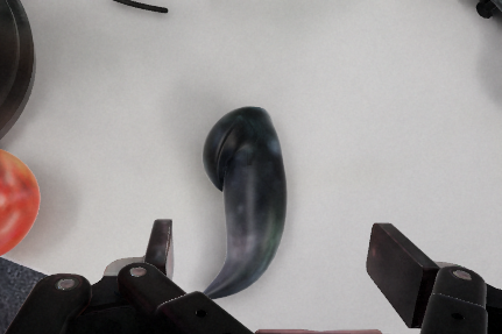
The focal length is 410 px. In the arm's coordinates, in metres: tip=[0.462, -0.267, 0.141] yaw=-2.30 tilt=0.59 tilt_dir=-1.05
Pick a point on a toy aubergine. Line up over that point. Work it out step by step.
Toy aubergine: at (244, 158)
Spot straight below the gripper: (203, 251)
Gap right in the picture ≈ 0.015 m
Gap up in the picture ≈ 0.054 m
Picture right, in the arm's axes = (cos(yaw), sin(yaw)) = (cos(-2.30), sin(-2.30)) = (-0.666, -0.746)
Picture up, in the arm's axes = (-sin(yaw), cos(yaw)) = (0.746, -0.666)
Move = gap right × picture right + gap up × picture up = 0.015 × (-0.666, -0.746) + 0.054 × (0.746, -0.666) = (0.030, -0.047) m
Target = tip + move = (0.462, -0.267) + (0.030, -0.047) = (0.492, -0.314) m
Length of the move = √(0.030² + (-0.047)²) = 0.056 m
Already lined up (within 0.02 m)? 0.056 ≥ 0.02, so no
